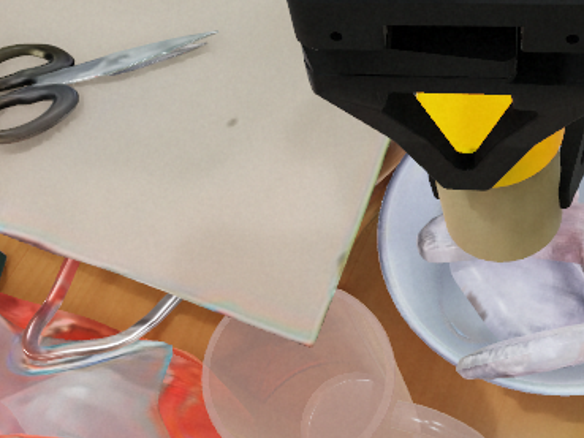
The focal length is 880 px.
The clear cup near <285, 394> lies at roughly 40.8 cm from the camera.
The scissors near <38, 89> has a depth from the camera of 42.8 cm.
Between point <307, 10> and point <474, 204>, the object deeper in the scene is point <474, 204>.
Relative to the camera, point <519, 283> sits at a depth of 39.4 cm.
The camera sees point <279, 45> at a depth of 42.4 cm.
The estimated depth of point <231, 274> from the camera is 36.9 cm.
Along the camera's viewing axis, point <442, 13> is 16.0 cm out.
